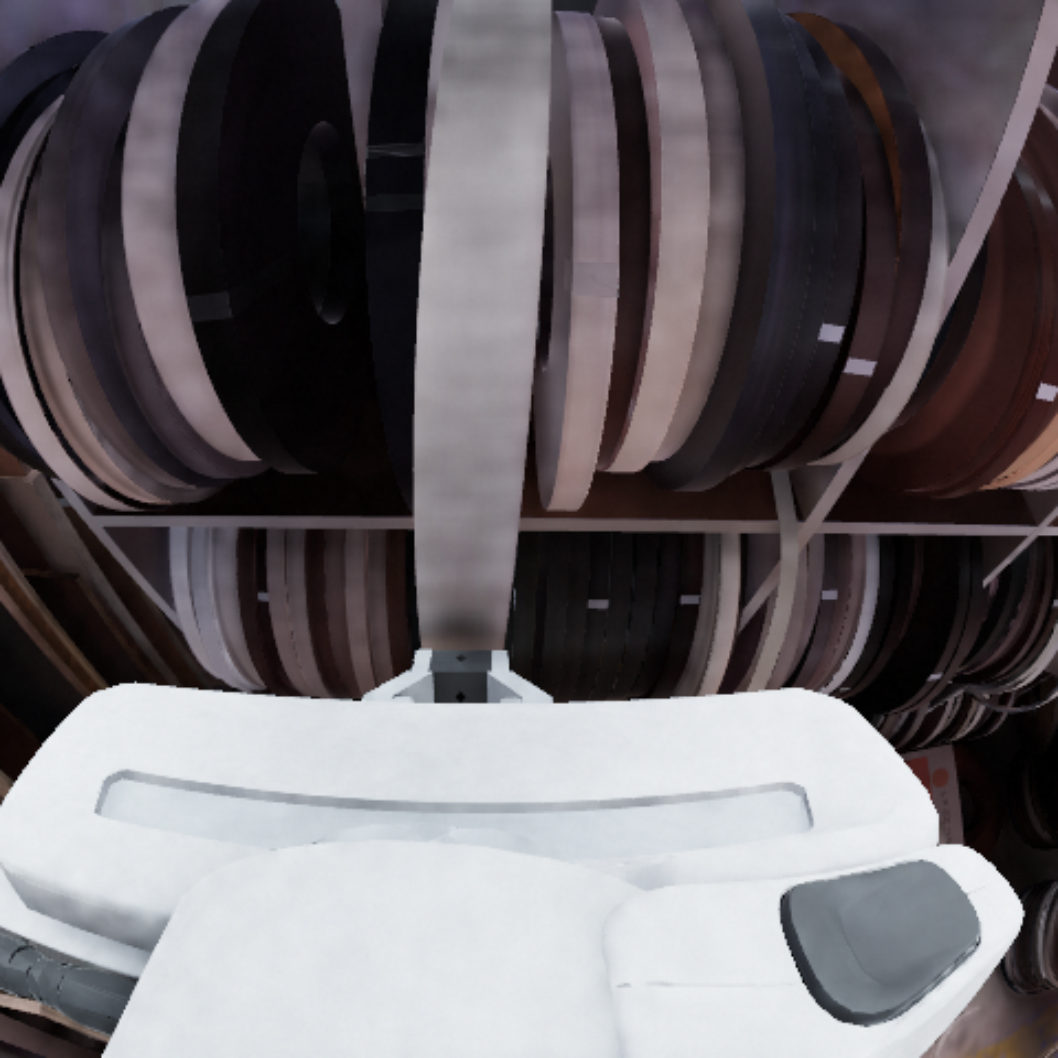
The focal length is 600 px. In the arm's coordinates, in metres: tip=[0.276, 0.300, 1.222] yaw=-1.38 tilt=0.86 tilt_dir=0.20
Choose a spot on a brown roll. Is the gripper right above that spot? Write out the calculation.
Brown roll: pixel (979, 384)
Where the gripper would land: (492, 856)
Gap right in the picture ≈ 0.352 m
Gap up in the picture ≈ 0.188 m
Picture right, in the arm's axes = (cos(yaw), sin(yaw)) = (cos(-1.38), sin(-1.38)) = (0.190, -0.982)
Picture up, in the arm's axes = (-sin(yaw), cos(yaw)) = (0.982, 0.190)
Move = gap right × picture right + gap up × picture up = 0.352 × (0.190, -0.982) + 0.188 × (0.982, 0.190) = (0.251, -0.310) m
Goal = tip + move = (0.276, 0.300) + (0.251, -0.310) = (0.527, -0.010) m
Length of the move = √(0.251² + (-0.310)²) = 0.399 m
Lined up (within 0.02 m)? 0.399 ≥ 0.02, so no
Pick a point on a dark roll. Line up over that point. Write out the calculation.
Dark roll: pixel (62, 175)
Where the gripper would land: (492, 856)
Gap right in the picture ≈ -0.208 m
Gap up in the picture ≈ 0.199 m
Picture right, in the arm's axes = (cos(yaw), sin(yaw)) = (cos(-1.38), sin(-1.38)) = (0.190, -0.982)
Picture up, in the arm's axes = (-sin(yaw), cos(yaw)) = (0.982, 0.190)
Move = gap right × picture right + gap up × picture up = -0.208 × (0.190, -0.982) + 0.199 × (0.982, 0.190) = (0.156, 0.242) m
Goal = tip + move = (0.276, 0.300) + (0.156, 0.242) = (0.432, 0.542) m
Length of the move = √(0.156² + 0.242²) = 0.288 m
Lined up to begin with (within 0.02 m)? 0.288 ≥ 0.02, so no
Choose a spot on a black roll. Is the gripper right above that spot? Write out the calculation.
Black roll: pixel (781, 247)
Where the gripper would land: (492, 856)
Gap right in the picture ≈ 0.138 m
Gap up in the picture ≈ 0.157 m
Picture right, in the arm's axes = (cos(yaw), sin(yaw)) = (cos(-1.38), sin(-1.38)) = (0.190, -0.982)
Picture up, in the arm's axes = (-sin(yaw), cos(yaw)) = (0.982, 0.190)
Move = gap right × picture right + gap up × picture up = 0.138 × (0.190, -0.982) + 0.157 × (0.982, 0.190) = (0.180, -0.106) m
Goal = tip + move = (0.276, 0.300) + (0.180, -0.106) = (0.456, 0.194) m
Length of the move = √(0.180² + (-0.106)²) = 0.209 m
Lined up (within 0.02 m)? 0.209 ≥ 0.02, so no
